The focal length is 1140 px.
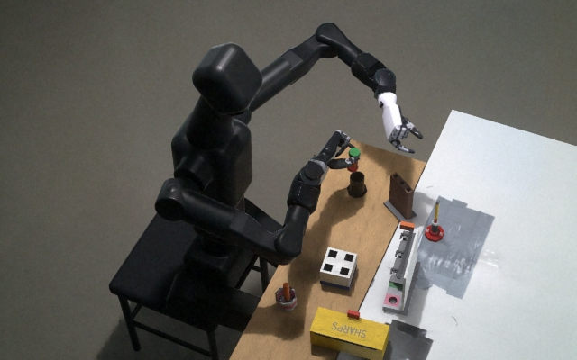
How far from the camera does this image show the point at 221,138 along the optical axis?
3.163 meters

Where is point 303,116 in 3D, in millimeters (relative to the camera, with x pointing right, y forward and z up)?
(63, 4789, 268)

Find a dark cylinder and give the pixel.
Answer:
[359,185]

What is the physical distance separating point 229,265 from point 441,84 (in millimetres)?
1682

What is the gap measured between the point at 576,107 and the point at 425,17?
811 millimetres

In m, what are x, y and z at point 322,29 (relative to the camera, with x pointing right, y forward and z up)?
(0.102, 3.447, 0.458)

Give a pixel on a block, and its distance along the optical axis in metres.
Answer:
[338,260], 3.368 metres

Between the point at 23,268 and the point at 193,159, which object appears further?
the point at 23,268

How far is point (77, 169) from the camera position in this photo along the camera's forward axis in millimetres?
4657

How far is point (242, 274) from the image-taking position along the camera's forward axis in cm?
378.8

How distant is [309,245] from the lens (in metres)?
3.488

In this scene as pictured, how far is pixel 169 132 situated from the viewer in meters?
4.760

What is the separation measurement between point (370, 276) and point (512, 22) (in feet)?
6.863

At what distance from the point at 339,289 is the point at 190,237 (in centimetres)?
70.4

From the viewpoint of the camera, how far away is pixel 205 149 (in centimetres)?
317.9

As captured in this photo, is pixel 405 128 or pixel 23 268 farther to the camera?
pixel 23 268

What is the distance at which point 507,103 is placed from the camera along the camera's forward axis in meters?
4.794

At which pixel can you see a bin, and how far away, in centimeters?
(363, 334), 320.4 centimeters

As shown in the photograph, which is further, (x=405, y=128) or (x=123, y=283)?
(x=123, y=283)

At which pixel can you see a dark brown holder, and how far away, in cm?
[404,193], 343.8 cm

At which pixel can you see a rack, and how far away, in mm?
(409, 274), 3273 mm

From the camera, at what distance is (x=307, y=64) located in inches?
134.81
